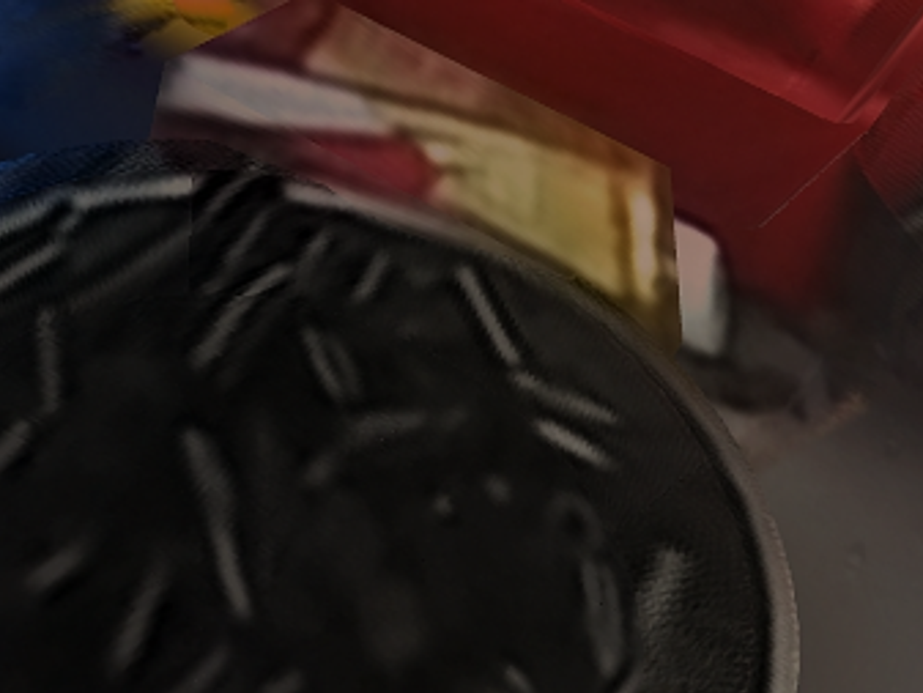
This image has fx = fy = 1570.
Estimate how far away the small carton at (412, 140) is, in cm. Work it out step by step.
Actual span ~ 12.7 cm
Opposite edges: (191, 49), (675, 249)
Apparent span = sqrt((675 - 191)**2 + (249 - 49)**2) = 524 px
Distance from the camera = focal length * actual span / apparent span = 1570 * 12.7 / 524 = 38.1 cm
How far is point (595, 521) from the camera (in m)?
0.357
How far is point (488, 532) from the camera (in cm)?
34.3
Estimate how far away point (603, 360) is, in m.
0.361
